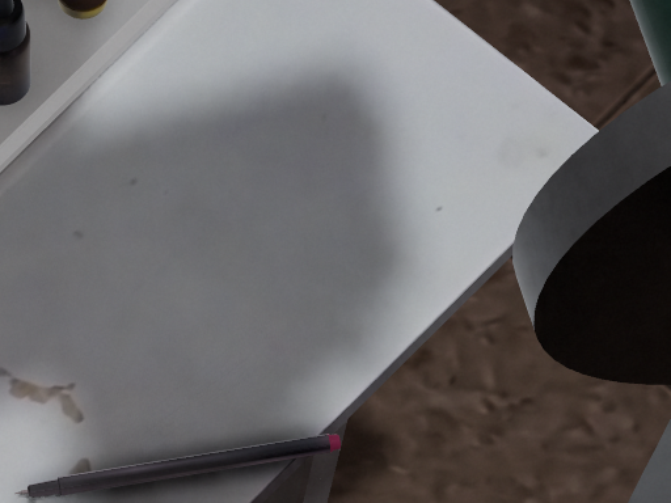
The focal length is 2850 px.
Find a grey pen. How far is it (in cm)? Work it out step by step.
Position in the image: (195, 461)
Opposite edges: (14, 493), (340, 441)
Size in the image = sqrt((340 - 14)**2 + (493 - 441)**2) = 330 px
True size ~ 15.0 cm
Depth = focal length * true size / size in the image = 2850 * 15.0 / 330 = 129.5 cm
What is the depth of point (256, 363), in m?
1.32
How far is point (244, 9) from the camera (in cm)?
141.1
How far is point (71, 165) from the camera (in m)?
1.37
